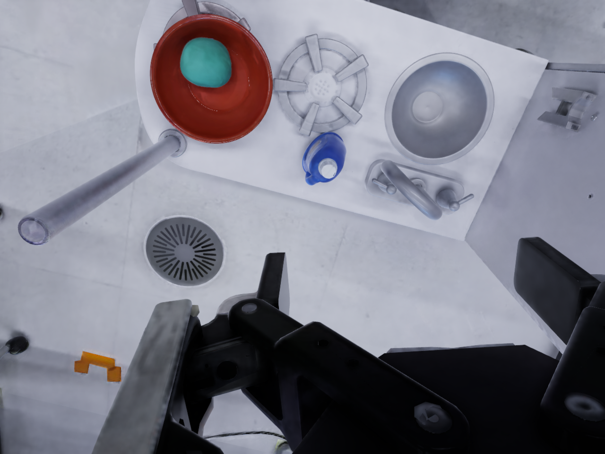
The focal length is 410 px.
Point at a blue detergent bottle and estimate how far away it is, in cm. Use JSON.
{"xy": [320, 145], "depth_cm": 58.0}
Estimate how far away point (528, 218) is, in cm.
55.7
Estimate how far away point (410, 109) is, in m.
0.687
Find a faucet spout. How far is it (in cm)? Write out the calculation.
Location: (428, 203)
Edges: (383, 161), (439, 218)
Size in pixels = √((439 − 383)² + (218 − 161)²) = 80 px
Physical size ≈ 10.6 cm
Depth = focal length × physical size ÷ size in pixels = 410 × 10.6 ÷ 80 = 54.3 cm
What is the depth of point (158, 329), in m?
0.100
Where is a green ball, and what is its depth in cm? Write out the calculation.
Location: (209, 58)
Edges: (179, 62), (231, 62)
Size in pixels = 231 − 179 = 52 px
Physical size ≈ 6.6 cm
Depth = focal length × physical size ÷ size in pixels = 410 × 6.6 ÷ 52 = 52.0 cm
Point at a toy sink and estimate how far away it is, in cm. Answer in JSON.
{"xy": [421, 127], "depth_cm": 69.7}
